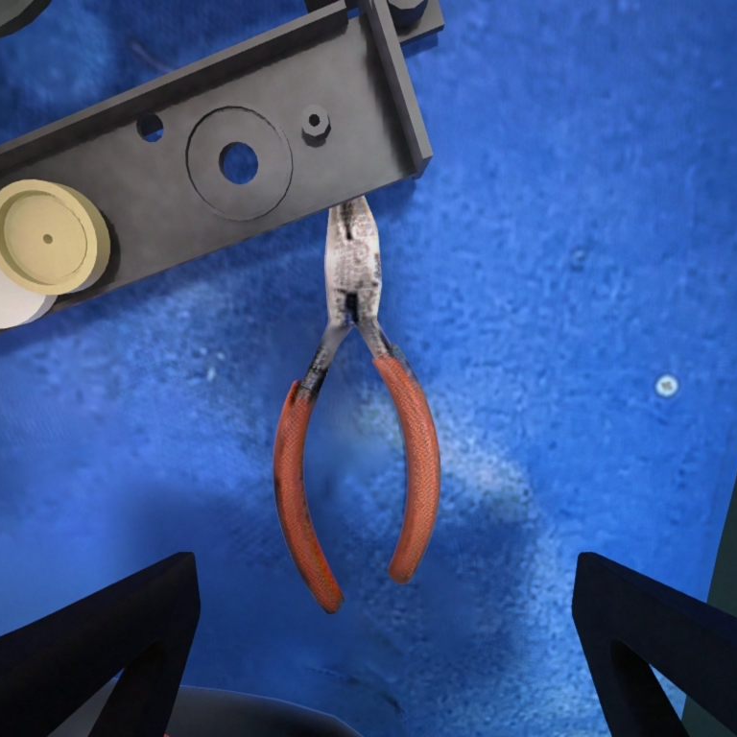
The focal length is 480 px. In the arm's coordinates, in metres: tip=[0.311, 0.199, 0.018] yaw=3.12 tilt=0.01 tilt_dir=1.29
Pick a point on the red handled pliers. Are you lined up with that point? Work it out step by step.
Red handled pliers: pixel (359, 228)
Spot straight below the gripper: (383, 454)
Offset right in the image ≈ -0.006 m
Offset up in the image ≈ 0.065 m
Image right, in the arm's axes = (cos(yaw), sin(yaw)) = (cos(3.12), sin(3.12)) = (-1.000, 0.022)
Image up, in the arm's axes = (-sin(yaw), cos(yaw)) = (-0.022, -1.000)
Move = offset right · image right + offset up · image up = -0.006 · (-1.000, 0.022) + 0.065 · (-0.022, -1.000) = (0.005, -0.065) m
Target = tip + move = (0.311, 0.199) + (0.005, -0.065) = (0.316, 0.134) m
Distance to move = √(0.005² + (-0.065)²) = 0.065 m
Lined up (within 0.02 m)? 0.065 ≥ 0.02, so no
